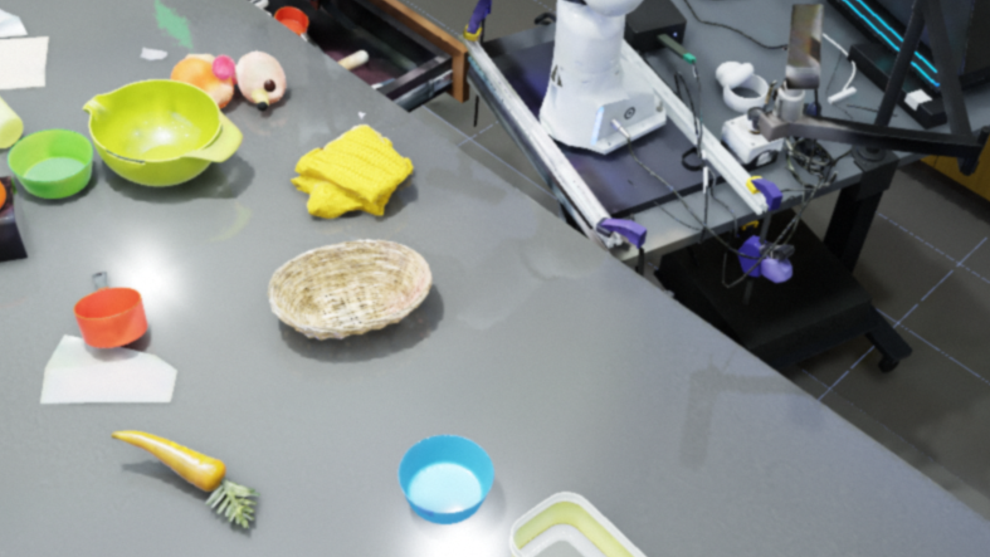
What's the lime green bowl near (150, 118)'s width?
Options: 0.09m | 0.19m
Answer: 0.19m
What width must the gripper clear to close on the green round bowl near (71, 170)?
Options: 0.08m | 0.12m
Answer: 0.12m
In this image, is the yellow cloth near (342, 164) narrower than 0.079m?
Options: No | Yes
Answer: No
